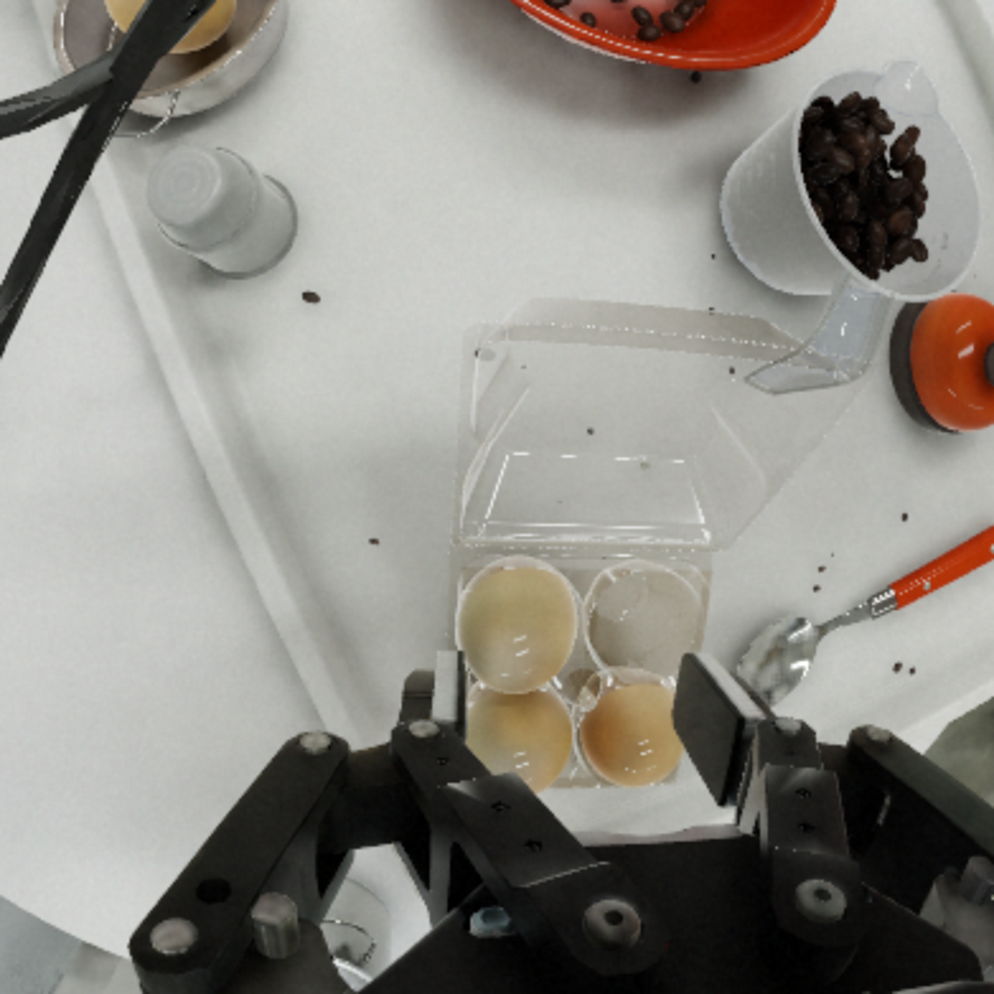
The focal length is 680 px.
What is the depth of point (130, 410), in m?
0.272
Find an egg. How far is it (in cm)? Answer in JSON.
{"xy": [494, 624], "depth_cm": 22.7}
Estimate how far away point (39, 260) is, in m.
0.080
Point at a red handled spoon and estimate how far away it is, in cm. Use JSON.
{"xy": [781, 672], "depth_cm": 29.3}
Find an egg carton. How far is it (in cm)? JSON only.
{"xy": [649, 395], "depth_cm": 20.0}
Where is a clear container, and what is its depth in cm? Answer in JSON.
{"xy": [776, 232], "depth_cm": 19.4}
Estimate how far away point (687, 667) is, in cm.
15.4
